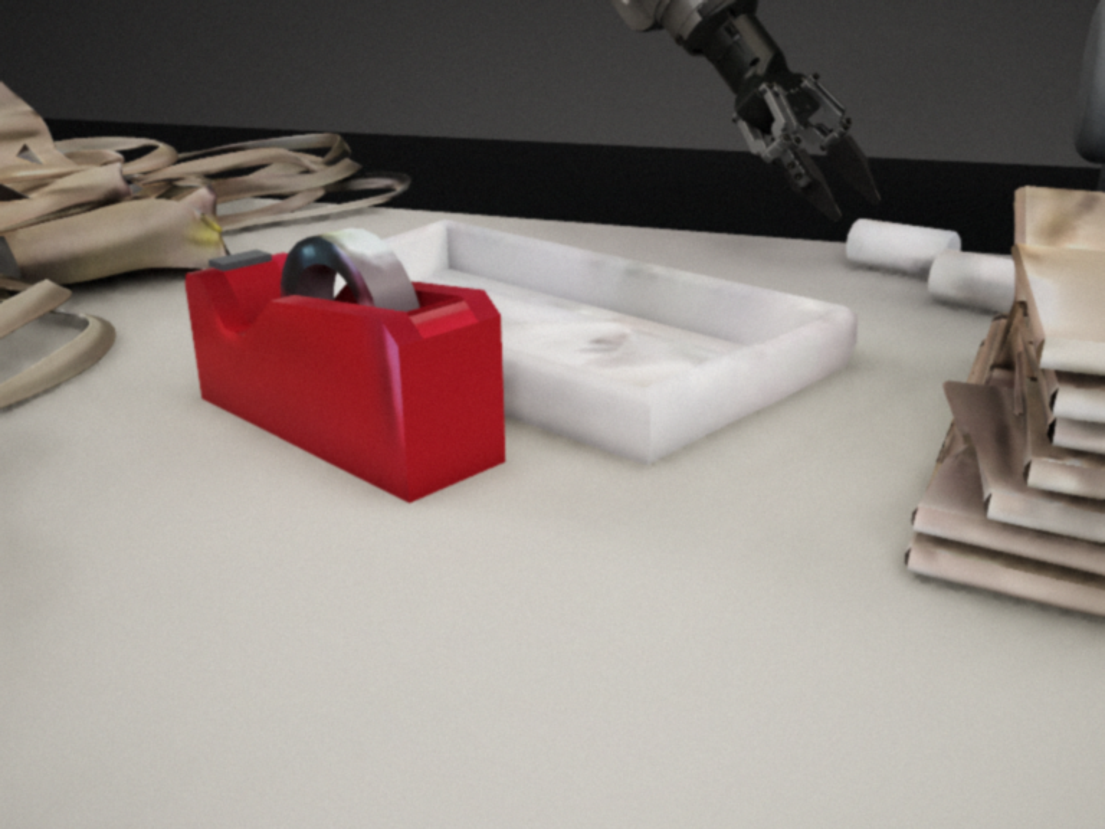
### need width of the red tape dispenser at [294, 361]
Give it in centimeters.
10.9

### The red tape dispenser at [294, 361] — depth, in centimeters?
53.1

